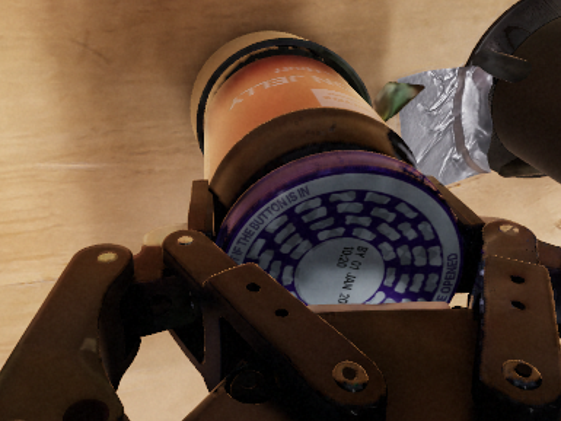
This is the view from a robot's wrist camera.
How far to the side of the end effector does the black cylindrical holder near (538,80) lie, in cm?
right by 11.2 centimetres
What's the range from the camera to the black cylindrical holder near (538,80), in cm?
21.5 centimetres
